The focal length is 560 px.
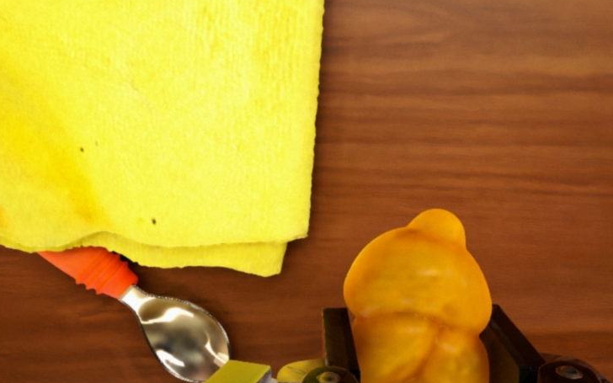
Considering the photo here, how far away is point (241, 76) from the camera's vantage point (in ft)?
0.665

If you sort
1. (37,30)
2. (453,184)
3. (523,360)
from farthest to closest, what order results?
(453,184) → (37,30) → (523,360)

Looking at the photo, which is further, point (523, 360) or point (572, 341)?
point (572, 341)

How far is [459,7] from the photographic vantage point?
0.210m

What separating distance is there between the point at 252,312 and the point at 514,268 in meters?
0.109

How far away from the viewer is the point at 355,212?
0.737 ft

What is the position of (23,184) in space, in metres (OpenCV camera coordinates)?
(-0.096, -0.002, 0.191)

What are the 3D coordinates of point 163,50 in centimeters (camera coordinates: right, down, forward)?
(-5.0, -5.0, 19.8)

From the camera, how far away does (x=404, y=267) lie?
5.48 inches

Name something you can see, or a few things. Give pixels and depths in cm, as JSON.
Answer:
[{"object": "spoon", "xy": [180, 340], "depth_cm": 23.2}]

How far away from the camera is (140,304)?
0.223m

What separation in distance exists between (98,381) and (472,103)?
191 mm

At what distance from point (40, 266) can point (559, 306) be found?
213 mm

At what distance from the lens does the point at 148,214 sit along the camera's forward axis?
0.201 meters

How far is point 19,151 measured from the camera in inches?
7.60

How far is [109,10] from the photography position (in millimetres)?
196

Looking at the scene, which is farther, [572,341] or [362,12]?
[572,341]

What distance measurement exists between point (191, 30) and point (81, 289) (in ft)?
0.373
